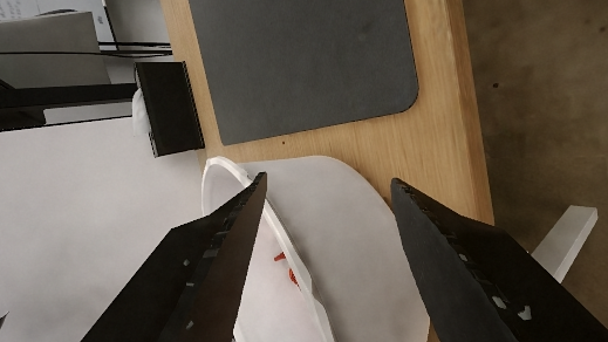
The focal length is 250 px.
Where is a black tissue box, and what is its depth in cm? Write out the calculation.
Location: (172, 95)
Edge pixels: (154, 62), (172, 154)
Size in the image = √((172 - 154)² + (154 - 62)²) = 94 px
Physical size ≈ 20.0 cm
Depth = focal length × physical size / size in the image = 250 × 20.0 / 94 = 53.2 cm
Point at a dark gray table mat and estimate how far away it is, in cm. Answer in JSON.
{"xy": [291, 2], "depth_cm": 21.9}
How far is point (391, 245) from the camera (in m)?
0.154
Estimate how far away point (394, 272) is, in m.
0.145
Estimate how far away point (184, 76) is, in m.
0.561
